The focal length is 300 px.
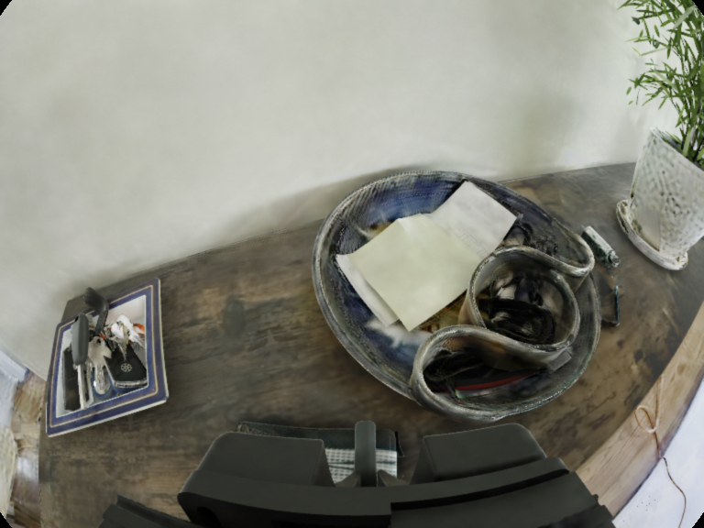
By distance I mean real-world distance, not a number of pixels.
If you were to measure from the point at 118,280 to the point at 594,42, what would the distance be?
31.41 inches

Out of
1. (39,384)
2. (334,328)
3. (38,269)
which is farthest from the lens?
(39,384)

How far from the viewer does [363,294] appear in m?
0.25

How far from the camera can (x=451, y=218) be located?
0.32 meters

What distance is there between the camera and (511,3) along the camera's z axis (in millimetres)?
217

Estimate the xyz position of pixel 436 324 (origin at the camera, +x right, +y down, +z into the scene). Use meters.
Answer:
(0.071, 0.050, 0.239)

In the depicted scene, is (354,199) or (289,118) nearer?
(289,118)

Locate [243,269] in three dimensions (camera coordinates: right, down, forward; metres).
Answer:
(-0.118, 0.006, 0.307)

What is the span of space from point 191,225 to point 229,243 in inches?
2.10

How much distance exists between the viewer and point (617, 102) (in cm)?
37.5

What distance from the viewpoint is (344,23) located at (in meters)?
0.21

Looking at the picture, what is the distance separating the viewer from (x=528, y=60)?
278 millimetres

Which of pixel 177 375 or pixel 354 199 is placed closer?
pixel 177 375

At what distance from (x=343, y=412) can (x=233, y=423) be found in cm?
8.7

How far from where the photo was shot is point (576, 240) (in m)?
0.25

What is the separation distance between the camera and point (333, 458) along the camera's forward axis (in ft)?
0.52

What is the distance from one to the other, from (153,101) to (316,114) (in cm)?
16.0
